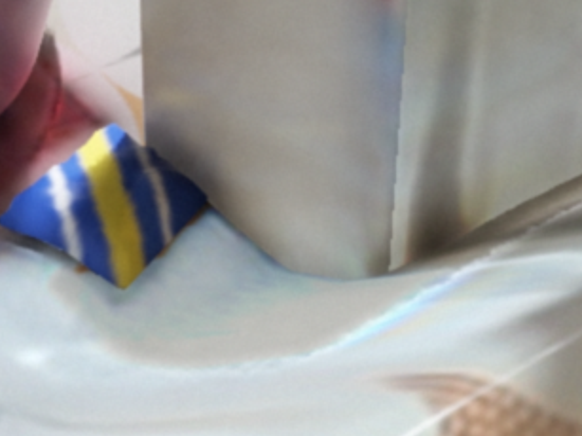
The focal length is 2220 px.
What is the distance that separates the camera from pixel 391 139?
0.375 meters

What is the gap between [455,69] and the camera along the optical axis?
375 millimetres

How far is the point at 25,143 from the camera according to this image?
44.5cm

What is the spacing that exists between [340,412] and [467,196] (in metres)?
0.090

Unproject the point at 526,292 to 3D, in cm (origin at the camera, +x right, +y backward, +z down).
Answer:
(3.5, -33.6, 1.1)

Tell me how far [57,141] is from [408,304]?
0.368ft

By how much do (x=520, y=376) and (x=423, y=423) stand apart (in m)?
0.016

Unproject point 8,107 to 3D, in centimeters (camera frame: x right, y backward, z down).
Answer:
(-5.8, -45.3, -2.3)

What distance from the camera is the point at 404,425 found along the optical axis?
306 millimetres

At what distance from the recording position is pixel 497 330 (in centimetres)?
32.4

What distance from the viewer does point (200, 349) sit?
0.390 meters

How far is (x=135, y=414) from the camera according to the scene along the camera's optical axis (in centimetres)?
36.8

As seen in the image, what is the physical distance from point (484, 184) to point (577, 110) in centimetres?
2.3

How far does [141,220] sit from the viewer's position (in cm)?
41.4
